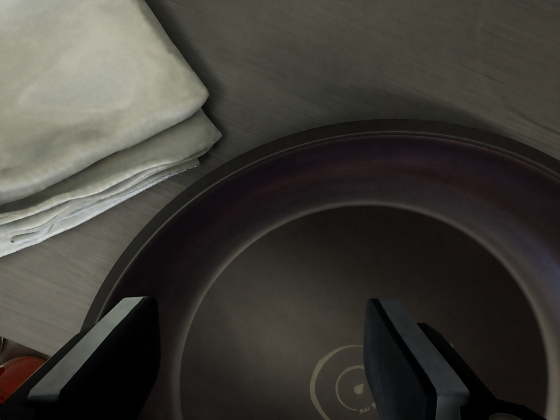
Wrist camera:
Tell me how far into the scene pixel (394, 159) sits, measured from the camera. Relative to the camera, pixel (394, 159) sits at a depth of 19.5 cm.
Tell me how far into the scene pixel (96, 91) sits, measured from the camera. Relative to the camera, pixel (96, 91) sits at a depth of 18.0 cm.
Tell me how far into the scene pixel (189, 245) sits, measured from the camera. Relative to the camera, pixel (189, 245) sits at a depth of 20.5 cm.
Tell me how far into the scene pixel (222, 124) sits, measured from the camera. Relative to the camera, pixel (222, 124) sits at a depth of 22.4 cm.
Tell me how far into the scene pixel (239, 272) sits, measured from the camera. Relative to the camera, pixel (239, 272) sits at a depth of 22.5 cm.
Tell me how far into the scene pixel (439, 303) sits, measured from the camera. Relative to the camera, pixel (439, 303) sits at a depth of 22.5 cm.
